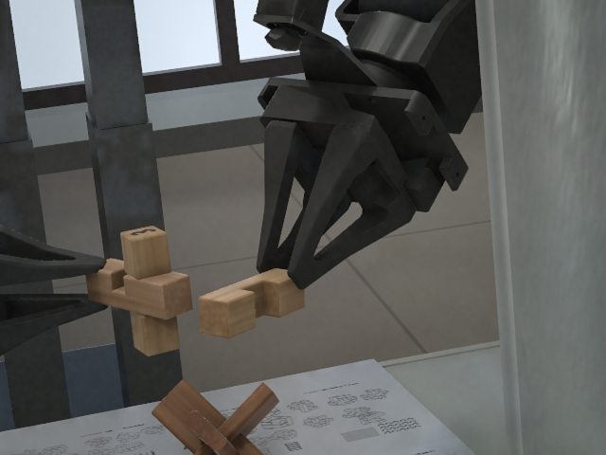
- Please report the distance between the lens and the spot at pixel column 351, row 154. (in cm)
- 88.8 cm
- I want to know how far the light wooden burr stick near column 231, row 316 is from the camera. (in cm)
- 85.6 cm
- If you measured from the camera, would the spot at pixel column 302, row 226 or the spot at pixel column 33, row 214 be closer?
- the spot at pixel column 302, row 226
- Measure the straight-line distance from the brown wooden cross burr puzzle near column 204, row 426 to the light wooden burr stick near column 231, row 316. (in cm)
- 18.0 cm
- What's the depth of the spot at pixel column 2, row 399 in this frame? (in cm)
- 201.5 cm
